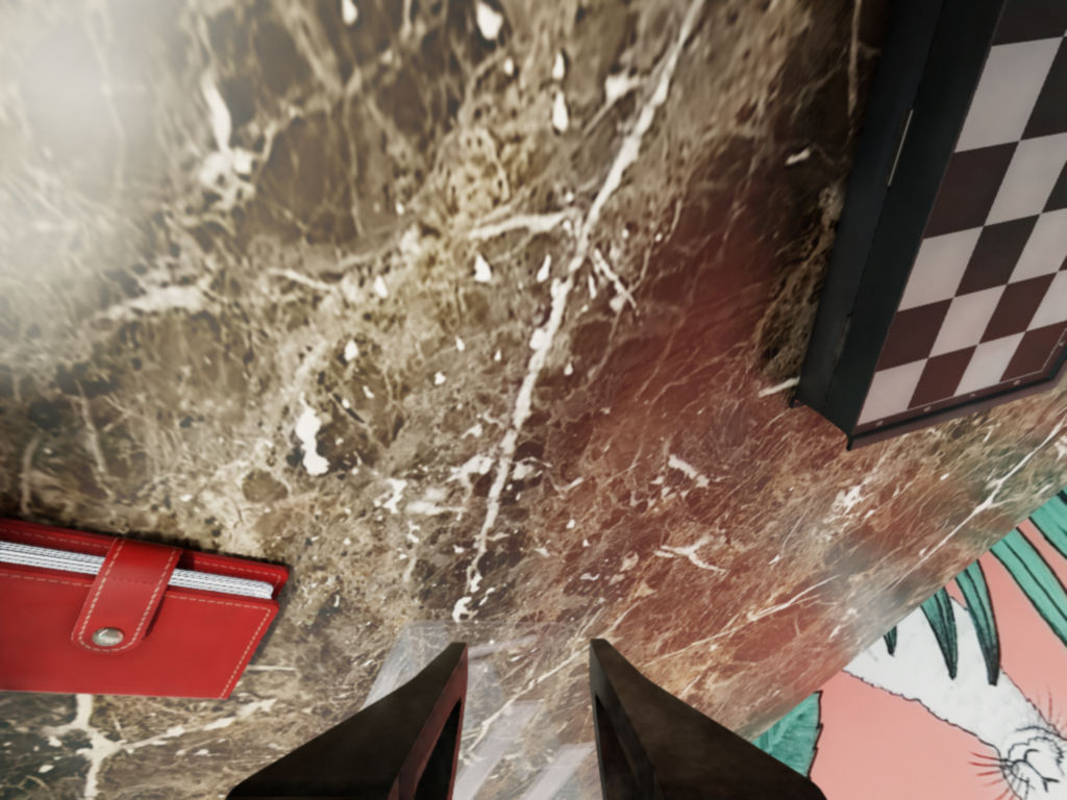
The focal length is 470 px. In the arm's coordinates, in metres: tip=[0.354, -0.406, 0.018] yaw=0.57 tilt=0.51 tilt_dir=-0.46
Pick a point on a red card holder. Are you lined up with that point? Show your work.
Red card holder: at (191, 606)
Spot straight below the gripper: (473, 463)
Offset right in the picture ~ -0.119 m
Offset up in the picture ~ -0.033 m
Picture right, in the arm's axes = (cos(yaw), sin(yaw)) = (cos(0.57), sin(0.57)) = (0.842, 0.540)
Picture up, in the arm's axes = (-sin(yaw), cos(yaw)) = (-0.540, 0.842)
Move = offset right * picture right + offset up * picture up = -0.119 * (0.842, 0.540) + (-0.033) * (-0.540, 0.842) = (-0.082, -0.092) m
New position = tip + move = (0.354, -0.406) + (-0.082, -0.092) = (0.272, -0.498) m
Distance to move = sqrt((-0.082)**2 + (-0.092)**2) = 0.123 m
Lined up (within 0.02 m)? 0.123 >= 0.02, so no
